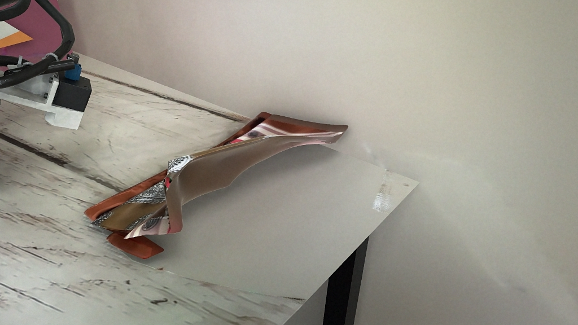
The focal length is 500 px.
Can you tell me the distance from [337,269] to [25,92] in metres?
0.380

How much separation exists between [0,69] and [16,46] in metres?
0.041

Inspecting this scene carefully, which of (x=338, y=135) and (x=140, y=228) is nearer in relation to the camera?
(x=140, y=228)

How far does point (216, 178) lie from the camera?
45.9cm

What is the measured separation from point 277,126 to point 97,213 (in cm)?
24.0

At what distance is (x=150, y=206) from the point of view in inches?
17.67

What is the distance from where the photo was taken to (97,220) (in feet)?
1.447

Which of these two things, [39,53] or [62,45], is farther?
[39,53]

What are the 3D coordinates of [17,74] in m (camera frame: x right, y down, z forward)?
(-0.228, -0.074, 0.420)

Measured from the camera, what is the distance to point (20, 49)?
72.4cm

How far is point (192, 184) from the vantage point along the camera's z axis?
1.386ft

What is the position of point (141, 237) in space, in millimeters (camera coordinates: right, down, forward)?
(-126, 64, 426)

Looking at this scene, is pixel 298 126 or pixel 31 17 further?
pixel 31 17

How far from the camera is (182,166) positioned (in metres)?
0.381

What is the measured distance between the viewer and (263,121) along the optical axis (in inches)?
24.68

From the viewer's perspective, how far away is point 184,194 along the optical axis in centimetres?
41.2

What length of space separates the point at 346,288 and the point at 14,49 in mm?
570

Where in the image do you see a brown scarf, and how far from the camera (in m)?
[128, 227], 0.420 m
